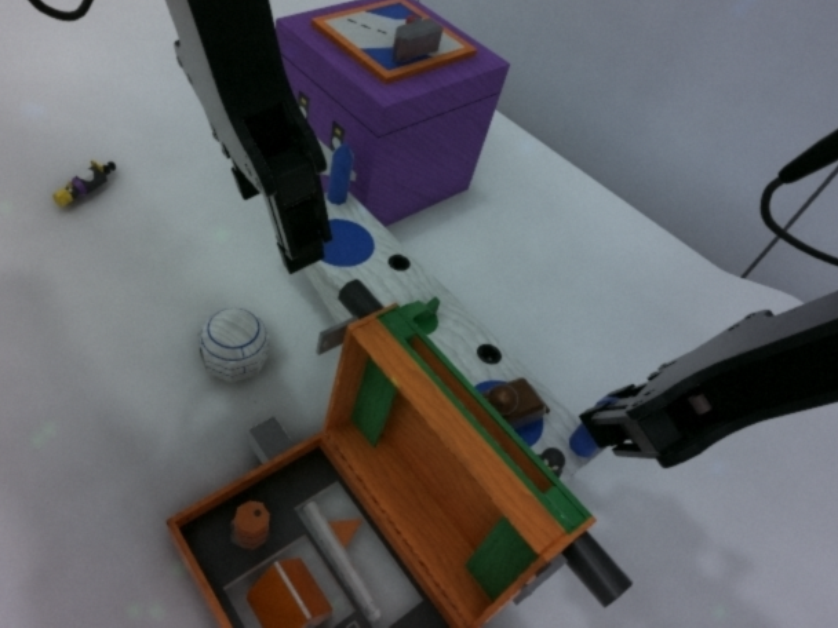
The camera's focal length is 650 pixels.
**Which one is more in the foreground, the case or the igloo? Answer in a sentence.**
It's the case.

**Ignore everything else; how wide is the igloo (cm)? Tell me briefly.**
roughly 4.1 centimetres

**For this image, determine the depth of the orange octagonal block. (Unit: cm) Tell me briefly.**
Maybe 30.1 centimetres.

